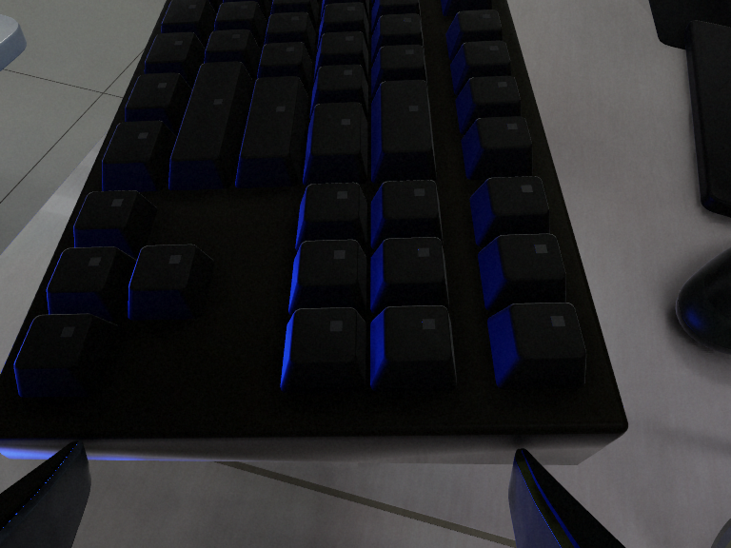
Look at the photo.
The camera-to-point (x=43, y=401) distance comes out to 11.6 cm.
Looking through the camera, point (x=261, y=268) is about 13.4 cm away.
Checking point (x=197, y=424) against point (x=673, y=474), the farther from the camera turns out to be point (x=673, y=474).
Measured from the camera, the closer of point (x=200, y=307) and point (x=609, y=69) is point (x=200, y=307).
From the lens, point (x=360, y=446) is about 11.5 cm away.
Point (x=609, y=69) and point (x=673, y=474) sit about 31.6 cm from each other.
